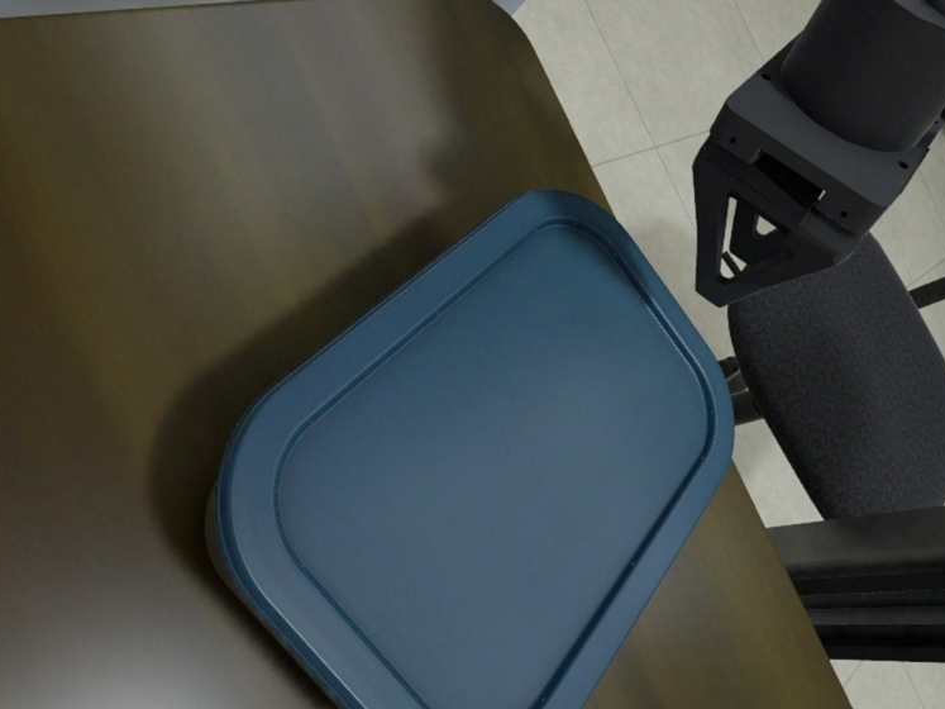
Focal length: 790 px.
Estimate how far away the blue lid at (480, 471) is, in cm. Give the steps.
True size: about 17.0 cm
Endpoints: (360, 316), (619, 648)
Size in pixels = sqrt((619 - 360)^2 + (648 - 316)^2) = 421 px
Depth = focal length * true size / size in pixels = 790 * 17.0 / 421 = 31.9 cm
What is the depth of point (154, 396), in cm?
31.2
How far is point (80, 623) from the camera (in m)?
0.278
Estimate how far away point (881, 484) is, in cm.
103.8
